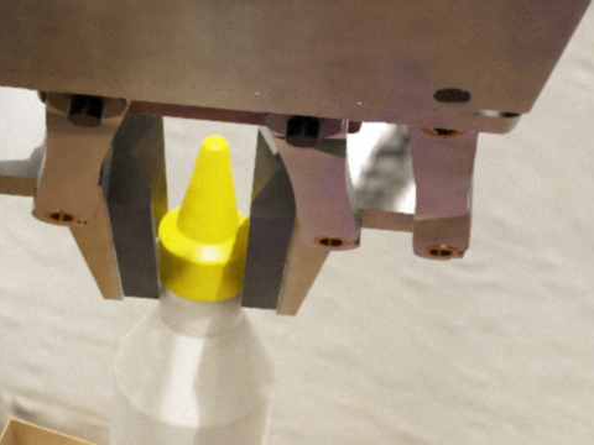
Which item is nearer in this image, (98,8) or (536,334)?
(98,8)

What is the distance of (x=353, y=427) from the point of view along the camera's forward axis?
17.55 inches

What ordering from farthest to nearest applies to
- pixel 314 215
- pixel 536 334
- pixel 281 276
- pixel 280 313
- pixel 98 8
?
pixel 536 334 → pixel 280 313 → pixel 281 276 → pixel 314 215 → pixel 98 8

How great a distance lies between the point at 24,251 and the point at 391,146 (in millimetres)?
209

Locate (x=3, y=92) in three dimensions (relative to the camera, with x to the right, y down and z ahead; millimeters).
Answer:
(-48, -22, 242)

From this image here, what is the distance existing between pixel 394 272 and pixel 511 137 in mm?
57

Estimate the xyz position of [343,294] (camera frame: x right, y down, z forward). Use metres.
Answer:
(0.013, 0.020, 0.414)

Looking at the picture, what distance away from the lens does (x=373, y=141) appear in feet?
0.800

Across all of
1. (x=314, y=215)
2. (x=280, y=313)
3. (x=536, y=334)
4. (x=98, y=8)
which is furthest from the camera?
(x=536, y=334)

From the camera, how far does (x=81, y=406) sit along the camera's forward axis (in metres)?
0.465

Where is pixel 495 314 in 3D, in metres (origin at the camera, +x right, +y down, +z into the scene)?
(0.055, 0.026, 0.407)

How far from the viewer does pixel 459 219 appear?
0.232m

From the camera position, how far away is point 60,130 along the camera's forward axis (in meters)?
0.204

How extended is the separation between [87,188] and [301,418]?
0.765ft

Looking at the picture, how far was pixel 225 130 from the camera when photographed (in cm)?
38.7

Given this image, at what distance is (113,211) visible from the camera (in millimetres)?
256

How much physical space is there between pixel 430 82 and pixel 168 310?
0.148 meters

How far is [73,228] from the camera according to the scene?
26.4 centimetres

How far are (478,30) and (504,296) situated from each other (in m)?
0.253

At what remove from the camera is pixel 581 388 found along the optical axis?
41.7cm

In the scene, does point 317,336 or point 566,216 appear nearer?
point 566,216

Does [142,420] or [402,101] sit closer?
[402,101]
